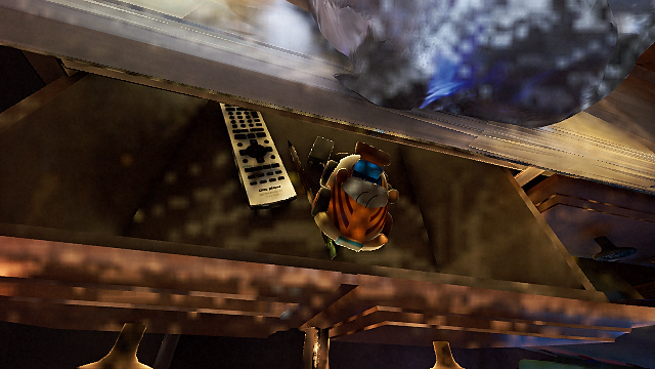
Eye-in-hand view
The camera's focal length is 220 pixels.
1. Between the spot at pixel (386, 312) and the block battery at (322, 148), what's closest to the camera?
Closer: the spot at pixel (386, 312)
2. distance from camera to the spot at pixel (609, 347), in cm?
Depth: 20.5 cm.
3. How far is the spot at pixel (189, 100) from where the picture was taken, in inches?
The camera is 10.5 in from the spot at pixel (189, 100).
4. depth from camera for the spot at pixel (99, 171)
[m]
Close to 0.153 m.
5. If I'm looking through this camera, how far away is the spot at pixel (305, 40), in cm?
11.8 cm, roughly.
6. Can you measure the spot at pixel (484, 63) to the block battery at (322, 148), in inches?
Straight line: 8.9 in.
